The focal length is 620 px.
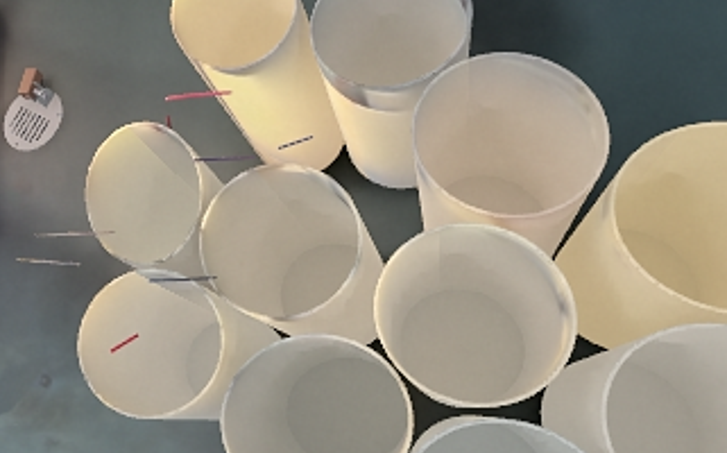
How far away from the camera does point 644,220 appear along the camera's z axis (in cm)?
47.7

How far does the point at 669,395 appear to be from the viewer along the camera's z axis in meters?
0.470

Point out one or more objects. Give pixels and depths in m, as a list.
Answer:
- large white tube (368, 21): 0.433 m

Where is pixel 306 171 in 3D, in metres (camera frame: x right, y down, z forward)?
(-0.036, -0.031, 0.347)

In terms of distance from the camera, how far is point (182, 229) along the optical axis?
20.29 inches

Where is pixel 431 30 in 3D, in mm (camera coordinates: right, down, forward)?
(37, -133, 442)

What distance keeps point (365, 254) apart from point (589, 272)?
4.73 inches

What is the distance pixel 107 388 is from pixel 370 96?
225 mm

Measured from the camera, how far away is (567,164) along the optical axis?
1.367ft

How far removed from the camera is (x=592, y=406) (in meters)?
0.322

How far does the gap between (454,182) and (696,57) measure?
0.612ft

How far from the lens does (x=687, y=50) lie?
0.535 m

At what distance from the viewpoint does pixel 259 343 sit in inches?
15.81

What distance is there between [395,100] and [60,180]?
369 mm

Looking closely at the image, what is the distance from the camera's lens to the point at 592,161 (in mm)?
363
